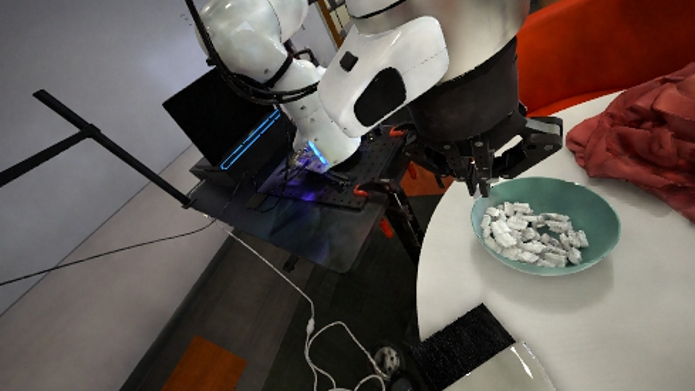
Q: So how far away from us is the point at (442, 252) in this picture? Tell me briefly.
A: 18 inches or so.
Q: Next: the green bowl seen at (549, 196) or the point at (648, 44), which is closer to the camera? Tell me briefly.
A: The green bowl seen at (549, 196), I think.
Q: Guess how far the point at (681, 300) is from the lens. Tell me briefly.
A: 11 inches or so.
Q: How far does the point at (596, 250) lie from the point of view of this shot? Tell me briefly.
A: Approximately 13 inches.
